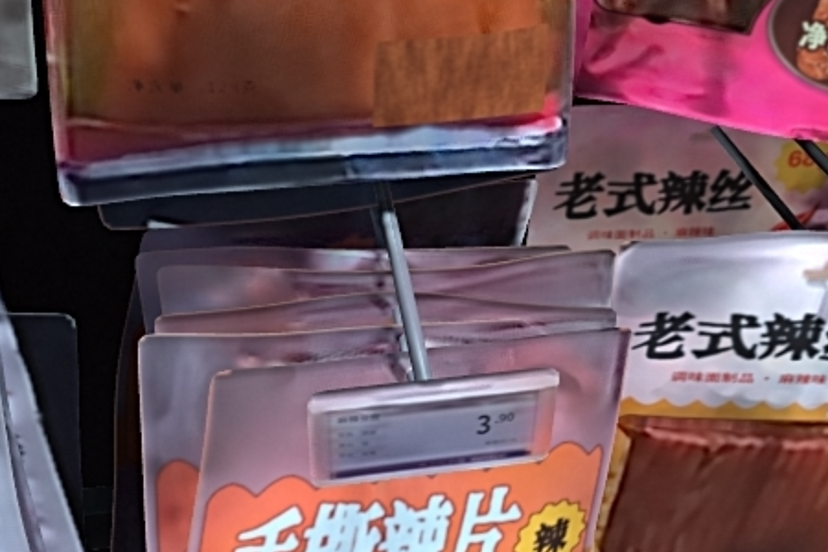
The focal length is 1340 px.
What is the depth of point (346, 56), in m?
0.433
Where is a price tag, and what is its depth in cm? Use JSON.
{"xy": [479, 427], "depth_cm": 43.1}
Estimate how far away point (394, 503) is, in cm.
50.1
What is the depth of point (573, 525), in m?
0.539
